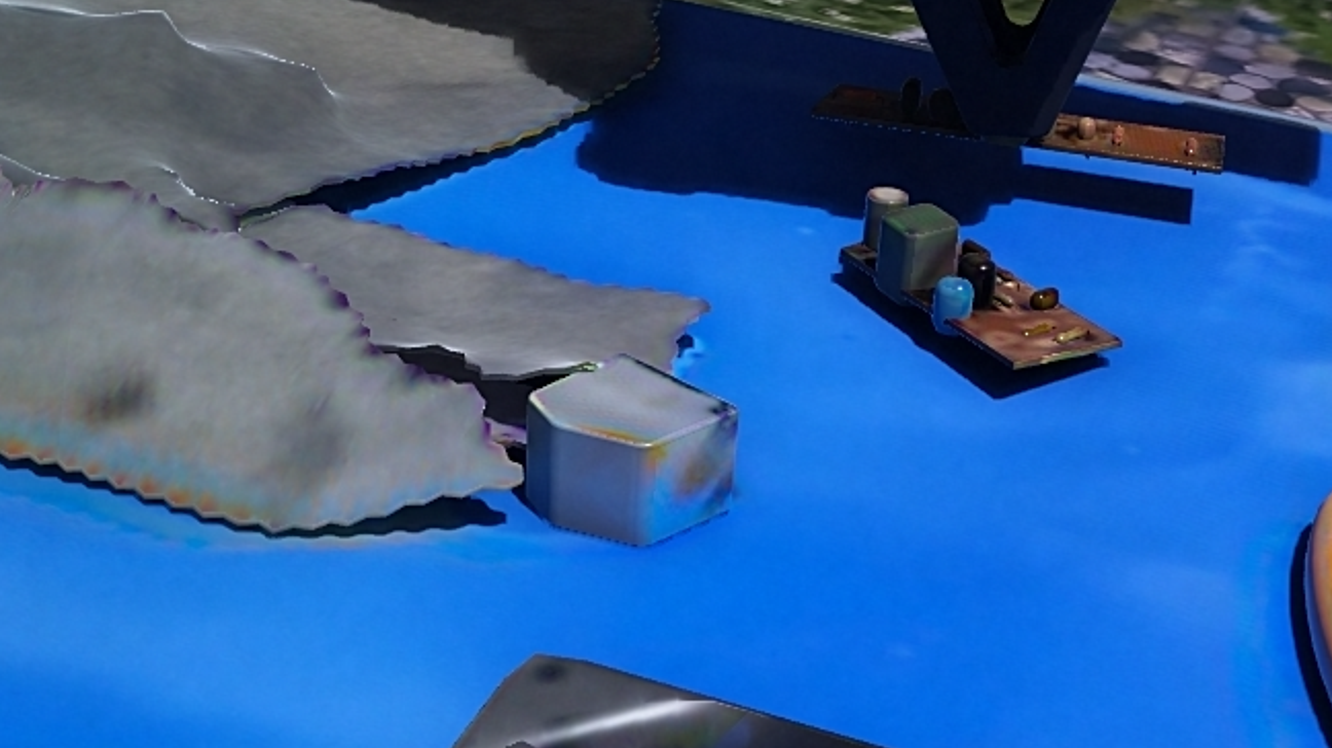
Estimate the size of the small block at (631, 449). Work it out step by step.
Physical span ~ 3.0 cm
Edges: (526, 441), (735, 458)
Span in pixels = sqrt((735 - 526)**2 + (458 - 441)**2) = 210 px
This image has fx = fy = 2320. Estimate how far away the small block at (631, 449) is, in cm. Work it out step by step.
Distance = focal length * physical span / span in pixels = 2320 * 3.0 / 210 = 33.1 cm
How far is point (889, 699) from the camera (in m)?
0.309
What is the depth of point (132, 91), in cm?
41.0
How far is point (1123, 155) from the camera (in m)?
0.420
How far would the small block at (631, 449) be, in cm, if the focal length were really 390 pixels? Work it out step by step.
Distance = focal length * physical span / span in pixels = 390 * 3.0 / 210 = 5.6 cm
